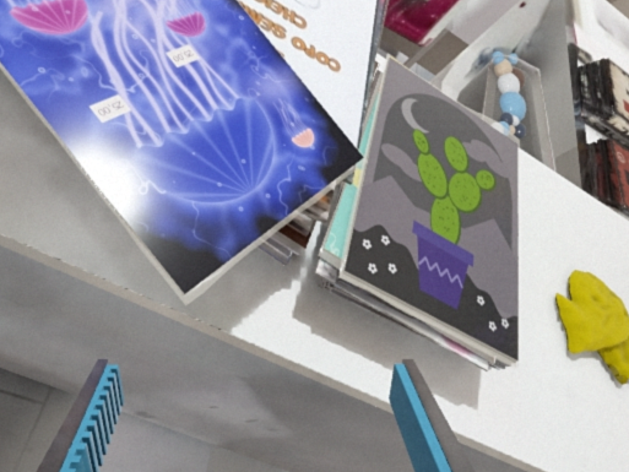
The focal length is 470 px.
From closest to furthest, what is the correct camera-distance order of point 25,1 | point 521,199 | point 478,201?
point 25,1, point 478,201, point 521,199

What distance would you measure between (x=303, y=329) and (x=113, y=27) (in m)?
0.295

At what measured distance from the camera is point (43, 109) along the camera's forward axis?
0.267m

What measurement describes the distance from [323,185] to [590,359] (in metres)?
0.495

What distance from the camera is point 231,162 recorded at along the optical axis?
32.7 centimetres

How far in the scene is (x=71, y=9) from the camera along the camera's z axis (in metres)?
0.305

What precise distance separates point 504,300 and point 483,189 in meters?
0.130

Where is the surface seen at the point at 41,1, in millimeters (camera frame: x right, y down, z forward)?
(-185, -156, 294)

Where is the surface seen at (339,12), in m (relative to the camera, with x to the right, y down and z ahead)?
(0.019, -0.218, 0.471)

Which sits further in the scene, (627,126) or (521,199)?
(627,126)

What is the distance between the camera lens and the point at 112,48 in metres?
0.310

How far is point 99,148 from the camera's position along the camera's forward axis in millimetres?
277

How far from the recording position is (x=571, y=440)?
577 millimetres

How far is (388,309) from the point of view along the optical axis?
0.434m

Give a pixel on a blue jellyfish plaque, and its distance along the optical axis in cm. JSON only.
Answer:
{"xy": [130, 0], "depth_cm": 33.5}

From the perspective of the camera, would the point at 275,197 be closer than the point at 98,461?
No

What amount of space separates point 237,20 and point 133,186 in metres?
0.189

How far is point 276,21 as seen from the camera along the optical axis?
41.7 centimetres
